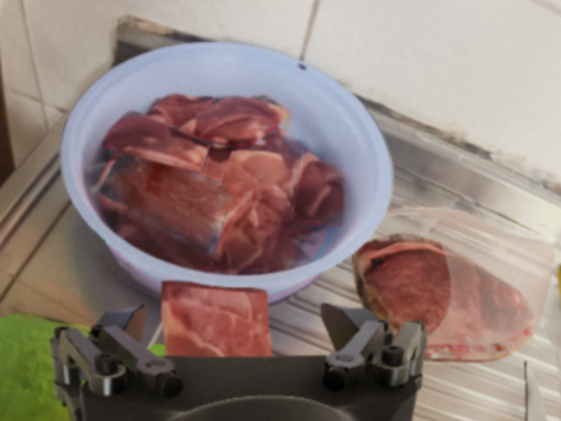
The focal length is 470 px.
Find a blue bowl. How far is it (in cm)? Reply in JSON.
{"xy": [266, 71], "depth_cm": 42.3}
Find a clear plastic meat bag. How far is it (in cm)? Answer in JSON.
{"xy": [516, 273], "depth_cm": 32.7}
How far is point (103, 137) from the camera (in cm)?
38.4
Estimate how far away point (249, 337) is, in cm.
29.1
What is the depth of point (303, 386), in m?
0.117
